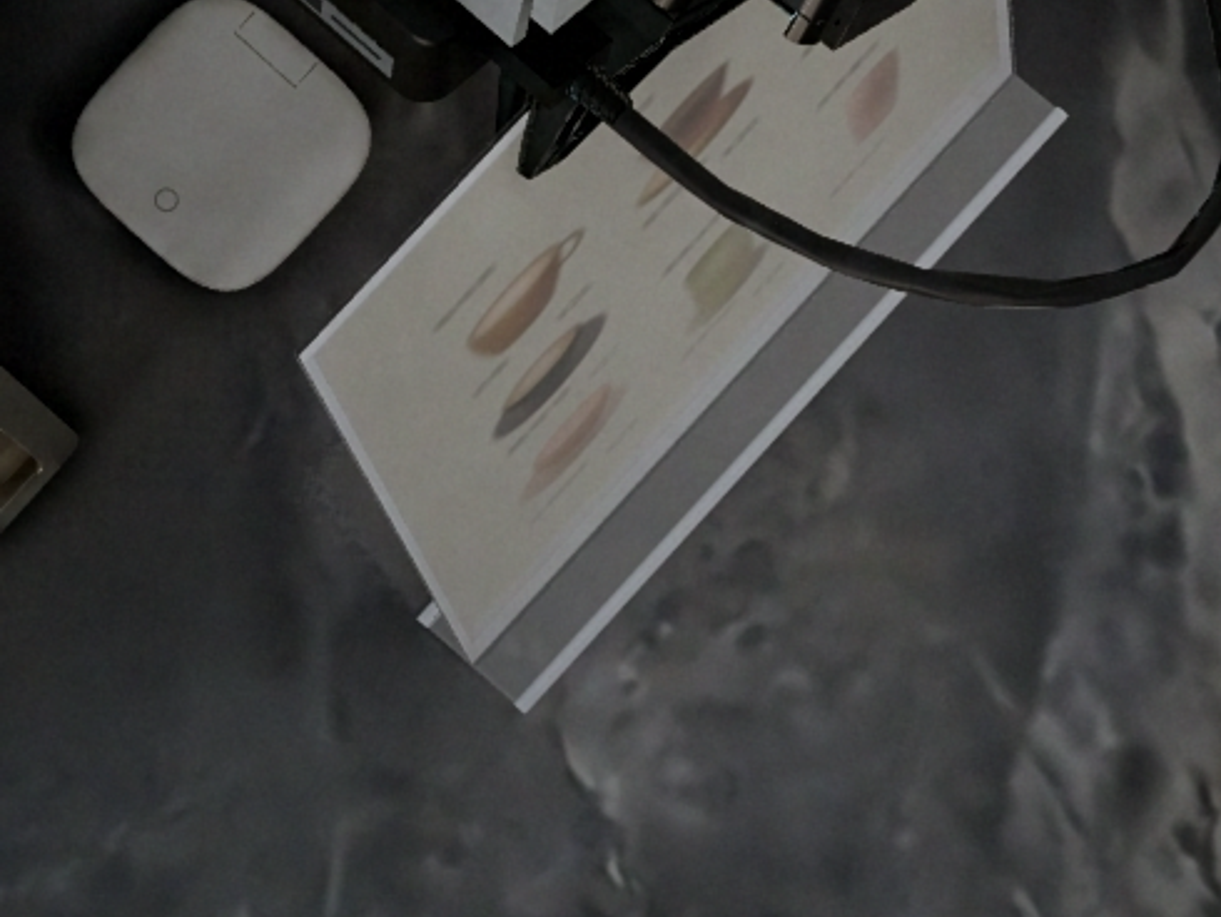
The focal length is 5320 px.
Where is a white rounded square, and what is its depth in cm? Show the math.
Position in the image: (255, 175)
Edges: (128, 57), (314, 226)
Size in the image = √((314 - 128)² + (226 - 57)²) = 251 px
Physical size ≈ 6.8 cm
Distance from the camera = focal length × physical size / size in the image = 5320 × 6.8 / 251 = 144.1 cm
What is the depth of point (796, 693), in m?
1.454
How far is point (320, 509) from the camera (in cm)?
144.7
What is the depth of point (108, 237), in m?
1.448
